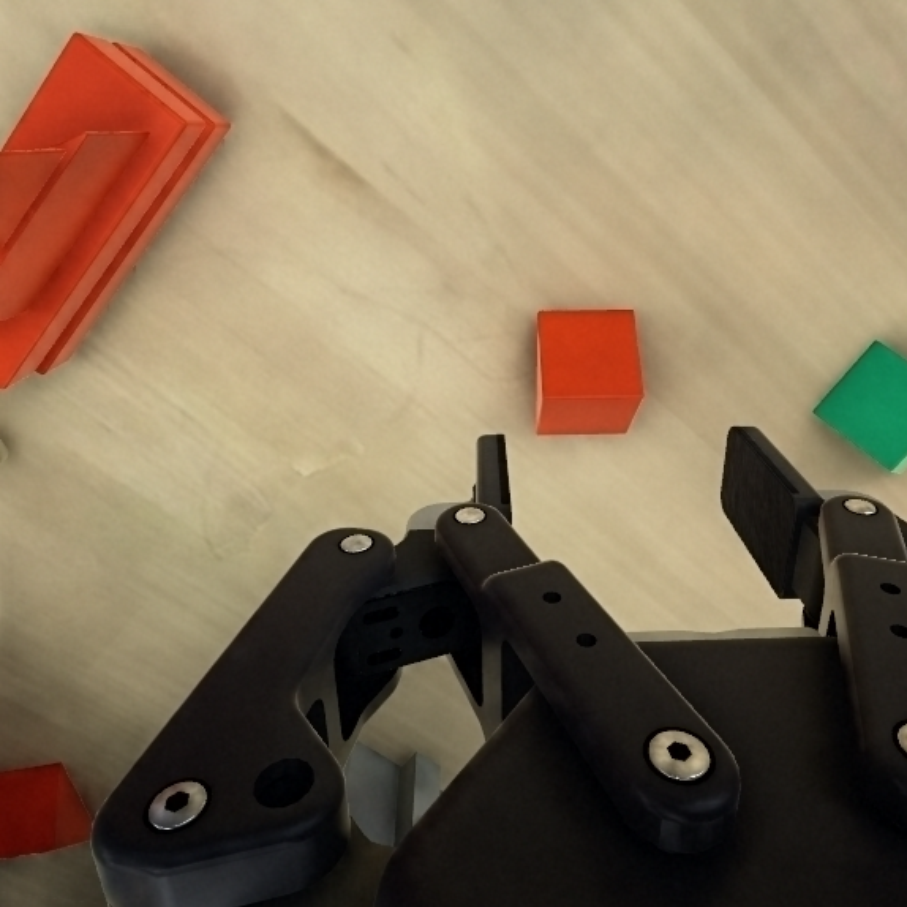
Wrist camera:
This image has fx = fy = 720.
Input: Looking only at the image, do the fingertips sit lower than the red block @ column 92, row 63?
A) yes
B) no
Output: A
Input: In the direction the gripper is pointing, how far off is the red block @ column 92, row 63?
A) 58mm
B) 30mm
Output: B
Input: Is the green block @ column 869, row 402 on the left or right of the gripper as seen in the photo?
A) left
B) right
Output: B
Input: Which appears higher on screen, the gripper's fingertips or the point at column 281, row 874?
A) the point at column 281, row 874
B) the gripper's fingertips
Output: B
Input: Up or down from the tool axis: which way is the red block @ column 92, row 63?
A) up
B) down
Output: A
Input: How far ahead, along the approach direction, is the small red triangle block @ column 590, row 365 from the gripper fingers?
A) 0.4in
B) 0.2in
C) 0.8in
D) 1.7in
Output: D
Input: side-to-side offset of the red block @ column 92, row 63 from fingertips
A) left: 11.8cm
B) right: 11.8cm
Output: A
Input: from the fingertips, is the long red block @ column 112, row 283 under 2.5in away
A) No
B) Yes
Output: A
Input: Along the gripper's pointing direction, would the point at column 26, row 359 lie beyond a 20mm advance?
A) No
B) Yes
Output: B
